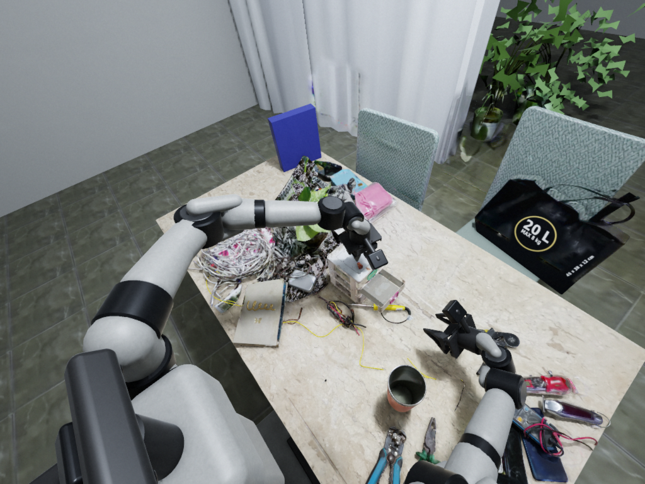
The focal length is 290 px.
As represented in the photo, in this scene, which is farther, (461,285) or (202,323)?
(202,323)

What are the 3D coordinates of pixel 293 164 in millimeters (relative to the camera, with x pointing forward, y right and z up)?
(1479, -150, 399)

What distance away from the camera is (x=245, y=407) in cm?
146.0

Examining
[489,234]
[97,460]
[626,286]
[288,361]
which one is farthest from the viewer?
[626,286]

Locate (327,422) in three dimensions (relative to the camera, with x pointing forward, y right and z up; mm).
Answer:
(774, 14, -484)

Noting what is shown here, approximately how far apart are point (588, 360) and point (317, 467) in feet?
2.599

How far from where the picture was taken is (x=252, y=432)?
2.099 feet

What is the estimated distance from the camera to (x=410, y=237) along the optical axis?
3.735 feet

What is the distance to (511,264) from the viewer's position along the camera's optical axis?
4.296ft

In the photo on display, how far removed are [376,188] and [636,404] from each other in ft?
5.020

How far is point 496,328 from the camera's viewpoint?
88.3 cm

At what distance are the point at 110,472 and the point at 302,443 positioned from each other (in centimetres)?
62.4

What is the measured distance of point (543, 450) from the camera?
0.665 m

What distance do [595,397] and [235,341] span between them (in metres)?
1.000

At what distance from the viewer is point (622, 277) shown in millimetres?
1687

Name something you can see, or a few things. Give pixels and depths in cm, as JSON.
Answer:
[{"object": "beige rectangular case", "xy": [257, 325], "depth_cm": 93.2}, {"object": "black tote bag", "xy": [561, 223], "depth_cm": 110.3}, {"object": "clear red hair clipper", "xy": [563, 385], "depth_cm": 73.2}, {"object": "orange tumbler", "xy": [409, 391], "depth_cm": 78.8}, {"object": "pink cloth", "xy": [366, 198], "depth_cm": 120.9}, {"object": "blue carton", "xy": [299, 142], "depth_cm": 141.3}]

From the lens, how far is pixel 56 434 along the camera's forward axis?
1472 millimetres

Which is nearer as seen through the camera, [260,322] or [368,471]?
[368,471]
